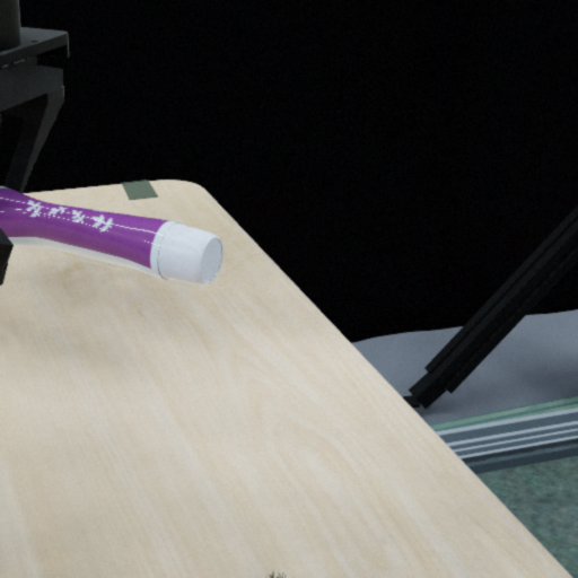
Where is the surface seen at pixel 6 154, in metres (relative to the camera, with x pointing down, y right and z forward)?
(-0.189, -0.396, 1.915)

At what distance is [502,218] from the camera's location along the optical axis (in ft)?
7.253

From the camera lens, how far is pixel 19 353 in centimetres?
70.3

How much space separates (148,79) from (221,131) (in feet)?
0.450

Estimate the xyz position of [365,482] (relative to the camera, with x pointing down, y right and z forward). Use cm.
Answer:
(8.3, 3.3, 58.3)

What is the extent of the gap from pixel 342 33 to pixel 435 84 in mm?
178

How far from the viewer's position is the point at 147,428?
2.060 feet

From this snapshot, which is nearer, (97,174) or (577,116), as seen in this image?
(97,174)

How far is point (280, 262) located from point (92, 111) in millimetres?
374

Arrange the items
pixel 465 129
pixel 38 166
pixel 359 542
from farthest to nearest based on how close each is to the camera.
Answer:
pixel 465 129 → pixel 38 166 → pixel 359 542

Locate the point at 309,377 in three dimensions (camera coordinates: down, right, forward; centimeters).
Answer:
(4.4, 1.0, 67.8)

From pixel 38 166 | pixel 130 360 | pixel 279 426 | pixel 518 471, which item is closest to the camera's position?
pixel 279 426

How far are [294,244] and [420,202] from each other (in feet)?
0.717

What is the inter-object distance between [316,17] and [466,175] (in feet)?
1.197

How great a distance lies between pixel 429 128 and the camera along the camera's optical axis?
2.127m

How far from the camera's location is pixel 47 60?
1.892 m

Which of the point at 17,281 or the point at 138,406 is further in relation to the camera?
the point at 17,281

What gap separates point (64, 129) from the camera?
193.3 centimetres

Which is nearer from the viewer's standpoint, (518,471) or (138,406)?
(138,406)

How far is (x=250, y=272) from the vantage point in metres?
0.812

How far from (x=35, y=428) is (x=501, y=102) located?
1.633 meters

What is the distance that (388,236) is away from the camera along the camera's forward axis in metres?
2.149

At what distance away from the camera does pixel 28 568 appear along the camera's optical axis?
20.54 inches
